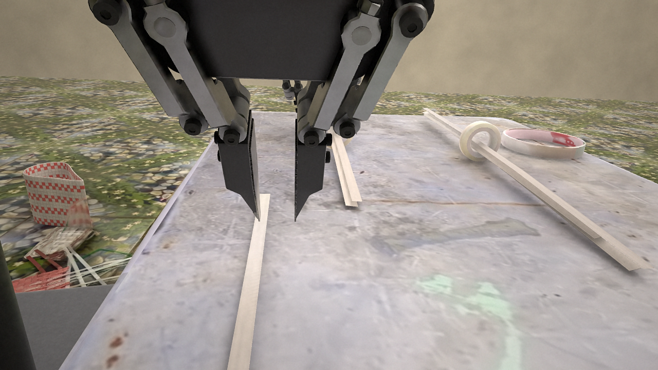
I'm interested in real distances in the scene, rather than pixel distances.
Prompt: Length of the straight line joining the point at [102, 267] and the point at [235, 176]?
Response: 42.5 inches

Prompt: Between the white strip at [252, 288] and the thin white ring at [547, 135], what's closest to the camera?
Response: The white strip

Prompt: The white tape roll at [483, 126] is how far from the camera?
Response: 16.0 inches

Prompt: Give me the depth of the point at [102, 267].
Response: 41.8 inches

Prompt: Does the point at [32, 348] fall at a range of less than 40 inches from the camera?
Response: Yes

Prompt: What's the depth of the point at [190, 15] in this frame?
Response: 4.4 inches

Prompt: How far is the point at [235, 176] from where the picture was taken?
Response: 6.4 inches

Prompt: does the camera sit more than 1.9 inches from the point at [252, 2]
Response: Yes

